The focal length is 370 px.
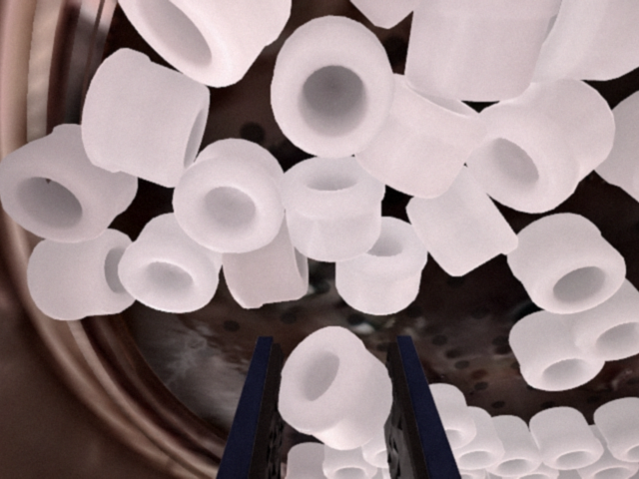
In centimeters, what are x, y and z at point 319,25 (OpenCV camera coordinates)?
(0.0, -3.9, 6.7)

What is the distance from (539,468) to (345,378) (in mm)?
141

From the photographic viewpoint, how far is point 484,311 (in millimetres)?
123

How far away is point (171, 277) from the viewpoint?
9.8cm

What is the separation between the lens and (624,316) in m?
0.10

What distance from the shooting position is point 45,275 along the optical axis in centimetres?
9.0

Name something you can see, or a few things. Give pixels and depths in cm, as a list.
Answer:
- white plastic cap (335, 412): 7.3 cm

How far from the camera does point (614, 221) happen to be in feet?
0.33

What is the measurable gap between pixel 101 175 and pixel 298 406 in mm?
65

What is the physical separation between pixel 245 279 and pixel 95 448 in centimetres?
9.0

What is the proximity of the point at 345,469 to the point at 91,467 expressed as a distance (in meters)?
0.10

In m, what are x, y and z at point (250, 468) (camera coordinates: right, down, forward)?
(-0.012, 0.040, 0.064)

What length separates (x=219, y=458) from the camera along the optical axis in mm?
170

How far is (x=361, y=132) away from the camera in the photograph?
0.07 m

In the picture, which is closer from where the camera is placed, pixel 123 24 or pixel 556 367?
pixel 123 24

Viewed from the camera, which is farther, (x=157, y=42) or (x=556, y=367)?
(x=556, y=367)

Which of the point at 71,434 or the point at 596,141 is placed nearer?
the point at 596,141

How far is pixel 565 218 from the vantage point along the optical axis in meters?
0.10
